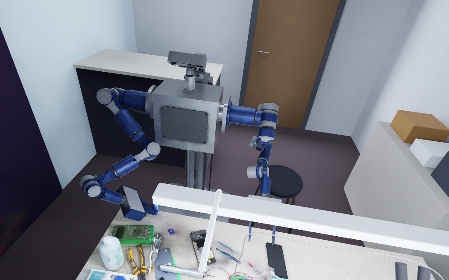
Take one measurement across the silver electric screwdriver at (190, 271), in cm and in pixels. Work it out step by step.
Actual size: about 21.6 cm
Opposite edges: (159, 266), (214, 276)
Size in pixels = sqrt((214 - 159)^2 + (276 - 266)^2) = 56 px
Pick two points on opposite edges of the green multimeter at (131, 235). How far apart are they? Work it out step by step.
Actual size: about 17.6 cm
Opposite edges: (110, 235), (153, 235)
Size in pixels = 153 - 110 = 43 px
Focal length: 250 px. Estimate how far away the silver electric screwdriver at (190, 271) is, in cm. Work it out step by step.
Depth = focal length * actual size / size in pixels = 250 * 21.6 / 56 = 96.4 cm
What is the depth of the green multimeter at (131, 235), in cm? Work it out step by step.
Depth = focal length * actual size / size in pixels = 250 * 17.6 / 43 = 102.3 cm
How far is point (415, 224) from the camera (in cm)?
151.7
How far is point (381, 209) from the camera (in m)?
1.87
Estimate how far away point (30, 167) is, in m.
1.82
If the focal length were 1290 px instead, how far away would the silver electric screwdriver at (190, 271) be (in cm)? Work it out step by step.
Depth = focal length * actual size / size in pixels = 1290 * 21.6 / 56 = 497.6 cm
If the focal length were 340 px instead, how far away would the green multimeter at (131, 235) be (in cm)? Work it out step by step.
Depth = focal length * actual size / size in pixels = 340 * 17.6 / 43 = 139.2 cm
